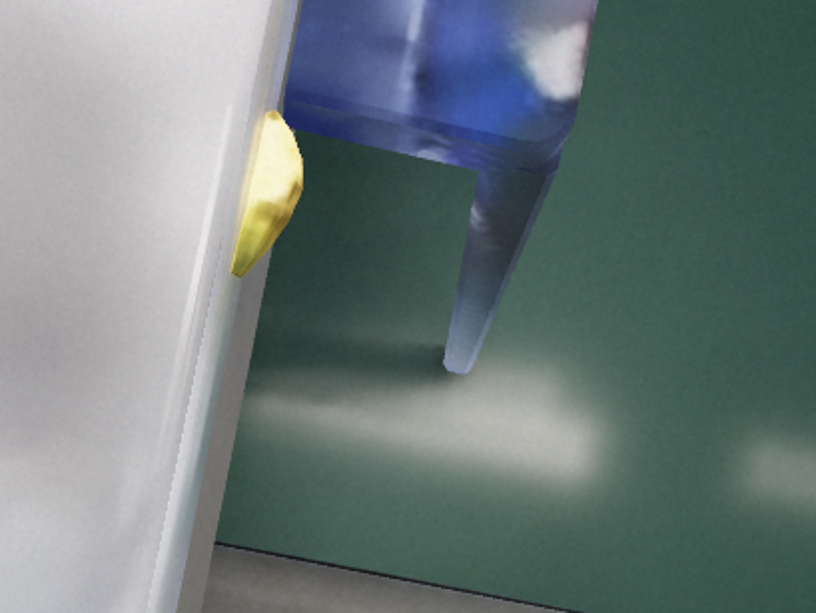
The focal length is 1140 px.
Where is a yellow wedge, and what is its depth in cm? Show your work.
Location: (260, 232)
Edges: (249, 192), (297, 203)
Size in pixels = sqrt((297 - 249)^2 + (203 - 192)^2) = 49 px
True size ≈ 1.5 cm
Distance from the camera = focal length * true size / size in pixels = 1140 * 1.5 / 49 = 34.9 cm
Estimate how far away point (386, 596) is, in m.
0.89
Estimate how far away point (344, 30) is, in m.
0.68
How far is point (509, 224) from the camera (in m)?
0.78
